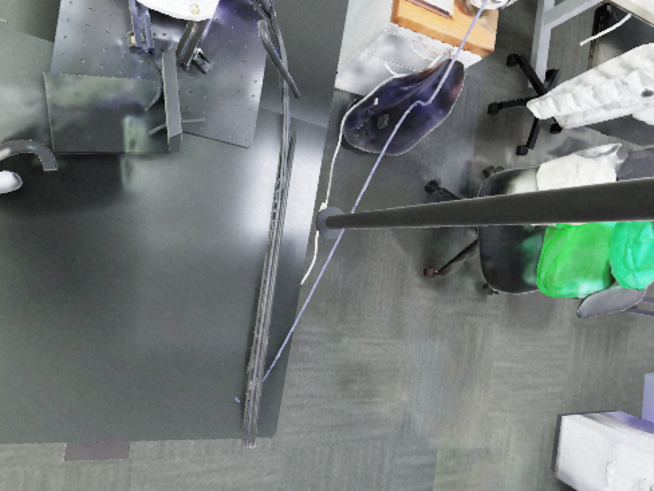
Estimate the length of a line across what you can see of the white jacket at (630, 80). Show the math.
Physical span ~ 24.4 cm
Edge pixels: (625, 53), (639, 120)
Span in the image = sqrt((639 - 625)**2 + (120 - 53)**2) = 68 px
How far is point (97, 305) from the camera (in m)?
0.561
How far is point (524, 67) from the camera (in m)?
1.854
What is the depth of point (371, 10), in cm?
121.3
